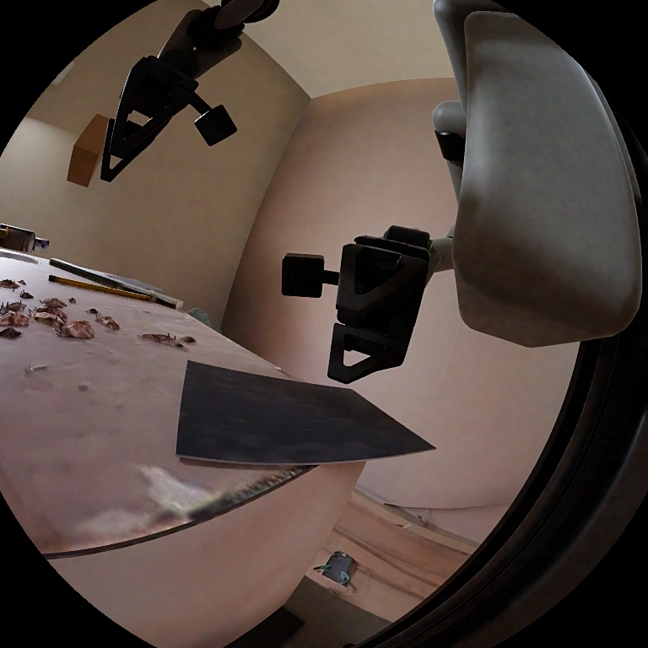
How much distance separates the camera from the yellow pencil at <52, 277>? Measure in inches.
6.5

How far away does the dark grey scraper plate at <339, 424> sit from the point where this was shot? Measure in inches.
4.9

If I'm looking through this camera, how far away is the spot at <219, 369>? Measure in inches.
5.8

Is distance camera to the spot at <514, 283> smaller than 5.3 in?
Yes.

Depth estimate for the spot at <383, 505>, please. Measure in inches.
38.2

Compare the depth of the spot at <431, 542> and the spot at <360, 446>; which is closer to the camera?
spot at <360, 446>

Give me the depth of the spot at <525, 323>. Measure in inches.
3.7

